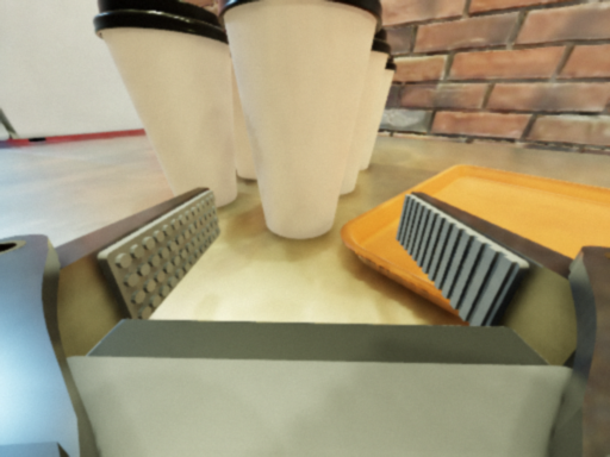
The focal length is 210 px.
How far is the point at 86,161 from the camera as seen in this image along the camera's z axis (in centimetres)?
35.6

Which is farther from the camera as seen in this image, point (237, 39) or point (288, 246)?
point (288, 246)

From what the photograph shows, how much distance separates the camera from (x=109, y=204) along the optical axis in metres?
0.21

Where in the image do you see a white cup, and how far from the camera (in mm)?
[284, 106], 112 mm

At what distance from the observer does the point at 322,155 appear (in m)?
0.13

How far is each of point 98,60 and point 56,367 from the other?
834mm

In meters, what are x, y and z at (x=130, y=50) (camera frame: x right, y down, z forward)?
(-0.112, -0.114, 0.136)

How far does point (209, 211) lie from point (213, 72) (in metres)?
0.13

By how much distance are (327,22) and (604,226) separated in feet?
0.94

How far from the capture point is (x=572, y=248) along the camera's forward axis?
15.8cm

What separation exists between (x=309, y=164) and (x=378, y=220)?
78 millimetres

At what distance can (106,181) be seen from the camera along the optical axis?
272 mm

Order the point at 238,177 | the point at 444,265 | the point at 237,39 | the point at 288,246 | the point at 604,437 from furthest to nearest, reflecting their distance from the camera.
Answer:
the point at 238,177, the point at 288,246, the point at 237,39, the point at 444,265, the point at 604,437

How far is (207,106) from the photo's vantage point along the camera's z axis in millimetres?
165

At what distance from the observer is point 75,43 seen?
1.608 ft

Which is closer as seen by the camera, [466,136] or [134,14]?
[134,14]

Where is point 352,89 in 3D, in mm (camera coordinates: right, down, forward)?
(26, -77, 118)

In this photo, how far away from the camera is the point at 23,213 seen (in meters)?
0.19
